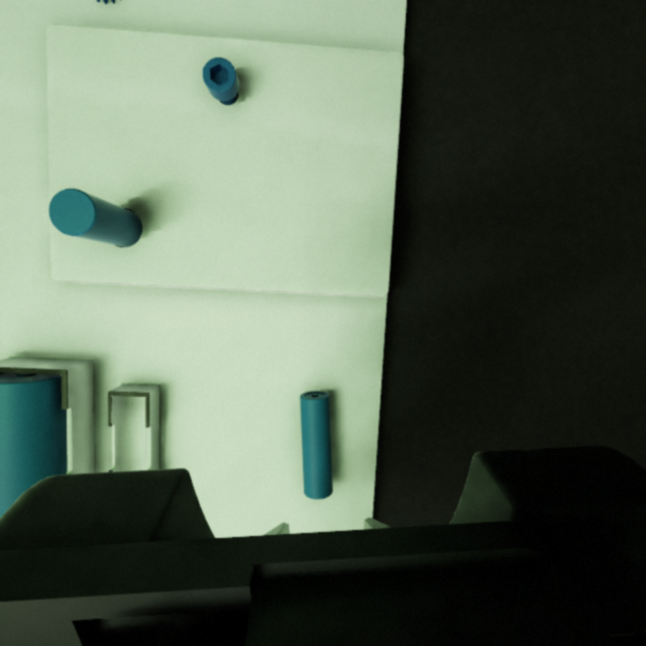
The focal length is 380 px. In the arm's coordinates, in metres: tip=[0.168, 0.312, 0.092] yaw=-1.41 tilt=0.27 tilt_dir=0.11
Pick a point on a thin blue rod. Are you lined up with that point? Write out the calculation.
Thin blue rod: at (312, 470)
Where the gripper would land: (322, 483)
Offset right in the picture: about -0.005 m
Offset up in the picture: about 0.007 m
Picture right, in the arm's axes = (cos(yaw), sin(yaw)) = (cos(-1.41), sin(-1.41)) = (0.160, -0.987)
Picture up, in the arm's axes = (-sin(yaw), cos(yaw)) = (0.987, 0.160)
Move = offset right * picture right + offset up * picture up = -0.005 * (0.160, -0.987) + 0.007 * (0.987, 0.160) = (0.006, 0.006) m
Target = tip + move = (0.168, 0.312) + (0.006, 0.006) = (0.174, 0.318) m
Length of the move = sqrt(0.006^2 + 0.006^2) = 0.008 m
Lined up (within 0.02 m)? 0.008 < 0.02, so yes
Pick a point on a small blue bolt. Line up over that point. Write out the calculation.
Small blue bolt: at (217, 76)
Where the gripper would land: (322, 483)
Offset right in the picture: about -0.035 m
Offset up in the picture: about 0.179 m
Picture right, in the arm's axes = (cos(yaw), sin(yaw)) = (cos(-1.41), sin(-1.41)) = (0.160, -0.987)
Picture up, in the arm's axes = (-sin(yaw), cos(yaw)) = (0.987, 0.160)
Move = offset right * picture right + offset up * picture up = -0.035 * (0.160, -0.987) + 0.179 * (0.987, 0.160) = (0.171, 0.063) m
Target = tip + move = (0.168, 0.312) + (0.171, 0.063) = (0.339, 0.375) m
Length of the move = sqrt(0.171^2 + 0.063^2) = 0.182 m
Lined up before moving (within 0.02 m)? 0.182 >= 0.02, so no
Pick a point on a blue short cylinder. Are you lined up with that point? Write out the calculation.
Blue short cylinder: at (80, 223)
Where the gripper would land: (322, 483)
Offset right in the picture: about -0.080 m
Offset up in the picture: about 0.118 m
Picture right, in the arm's axes = (cos(yaw), sin(yaw)) = (cos(-1.41), sin(-1.41)) = (0.160, -0.987)
Picture up, in the arm's axes = (-sin(yaw), cos(yaw)) = (0.987, 0.160)
Move = offset right * picture right + offset up * picture up = -0.080 * (0.160, -0.987) + 0.118 * (0.987, 0.160) = (0.104, 0.098) m
Target = tip + move = (0.168, 0.312) + (0.104, 0.098) = (0.272, 0.410) m
Length of the move = sqrt(0.104^2 + 0.098^2) = 0.143 m
Lined up (within 0.02 m)? 0.143 >= 0.02, so no
